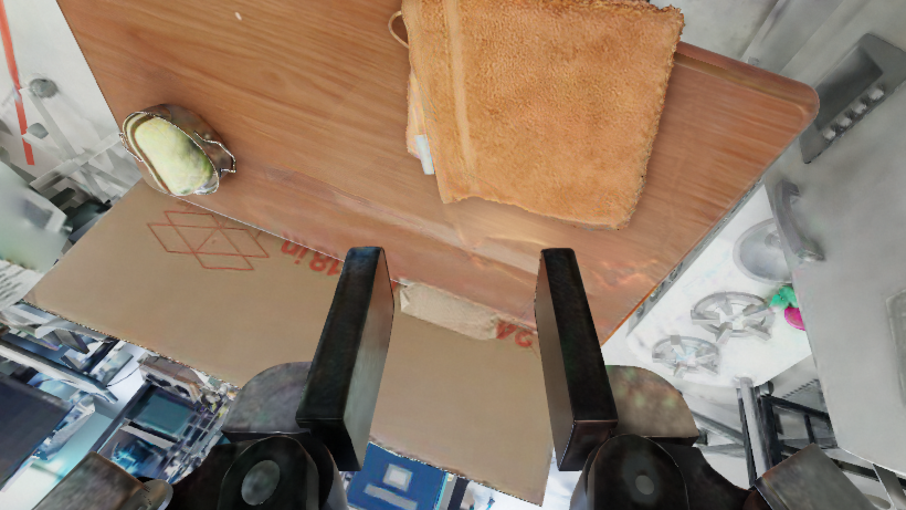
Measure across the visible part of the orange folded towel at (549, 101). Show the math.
Actual size ~ 17.9 cm
Opposite edges: (408, 75), (658, 122)
Apparent size = sqrt((658 - 408)**2 + (122 - 75)**2) = 254 px
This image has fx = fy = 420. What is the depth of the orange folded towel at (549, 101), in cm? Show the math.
Distance from the camera = focal length * actual size / apparent size = 420 * 17.9 / 254 = 29.6 cm
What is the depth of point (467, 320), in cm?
50.3
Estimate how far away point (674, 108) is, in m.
0.28
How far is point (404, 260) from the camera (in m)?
0.49
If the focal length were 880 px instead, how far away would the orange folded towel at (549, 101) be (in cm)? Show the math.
Distance from the camera = focal length * actual size / apparent size = 880 * 17.9 / 254 = 62.0 cm
